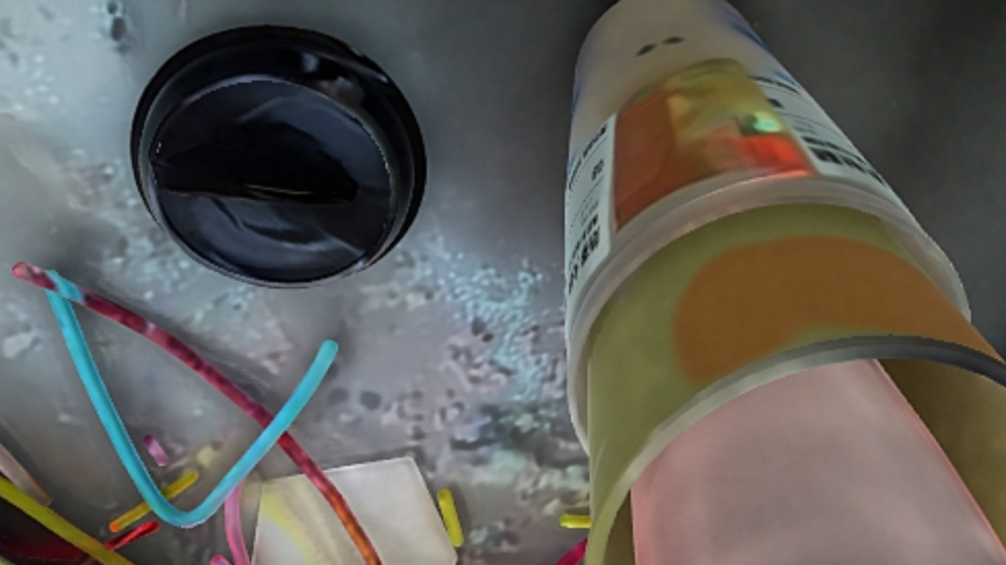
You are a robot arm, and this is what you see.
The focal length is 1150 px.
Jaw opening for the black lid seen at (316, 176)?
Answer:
Approximately 0.090 meters.
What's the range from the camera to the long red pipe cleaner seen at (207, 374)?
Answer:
Approximately 0.402 meters.
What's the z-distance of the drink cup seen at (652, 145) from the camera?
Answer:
Approximately 0.247 meters.
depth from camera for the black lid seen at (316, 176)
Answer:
Approximately 0.348 meters.
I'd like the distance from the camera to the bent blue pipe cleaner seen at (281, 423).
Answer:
Approximately 0.403 meters.
